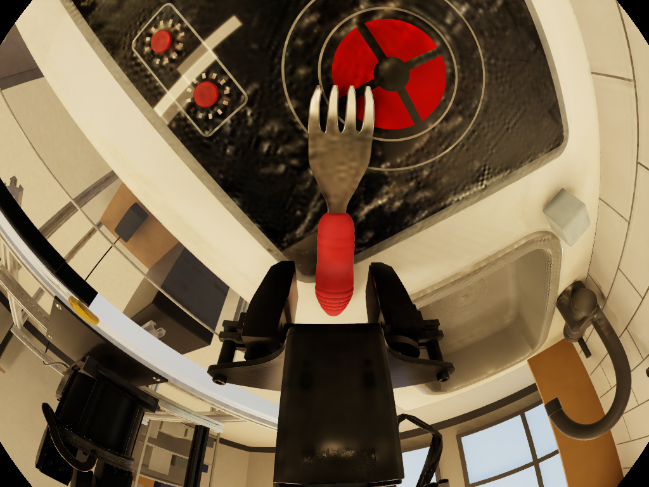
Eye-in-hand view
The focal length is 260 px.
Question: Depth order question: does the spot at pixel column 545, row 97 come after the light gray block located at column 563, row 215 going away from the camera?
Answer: No

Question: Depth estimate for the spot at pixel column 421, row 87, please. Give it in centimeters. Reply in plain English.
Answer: The camera is separated from the spot at pixel column 421, row 87 by 9.3 centimeters.

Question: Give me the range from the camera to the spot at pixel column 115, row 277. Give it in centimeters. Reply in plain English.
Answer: Measured from the camera, the spot at pixel column 115, row 277 is 93.3 centimeters away.

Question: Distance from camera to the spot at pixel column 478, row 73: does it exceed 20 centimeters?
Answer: No

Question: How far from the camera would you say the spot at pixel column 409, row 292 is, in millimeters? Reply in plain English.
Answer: In this image, the depth of the spot at pixel column 409, row 292 is roughly 173 millimeters.

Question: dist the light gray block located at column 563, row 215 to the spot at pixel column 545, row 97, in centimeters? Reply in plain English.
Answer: The vector from the light gray block located at column 563, row 215 to the spot at pixel column 545, row 97 has a length of 7.1 centimeters.

